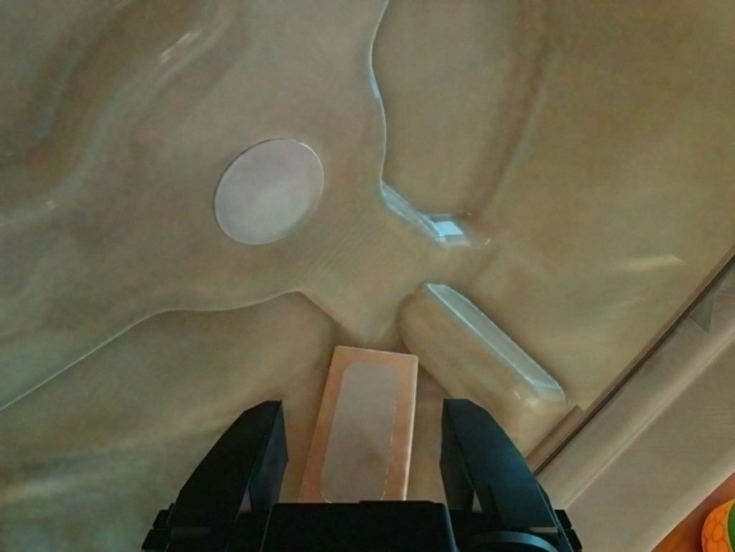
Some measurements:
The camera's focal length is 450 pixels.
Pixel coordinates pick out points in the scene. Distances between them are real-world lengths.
Query: how far between the point at (453, 273) and the point at (128, 357)
Answer in a sentence.
Result: They're about 123 mm apart.
Query: how far between the point at (602, 530) and the point at (491, 12)
Answer in a sentence.
Result: They're about 178 mm apart.
Query: how far between the point at (36, 22) and the point at (99, 543)
Answer in a sentence.
Result: They're about 134 mm apart.
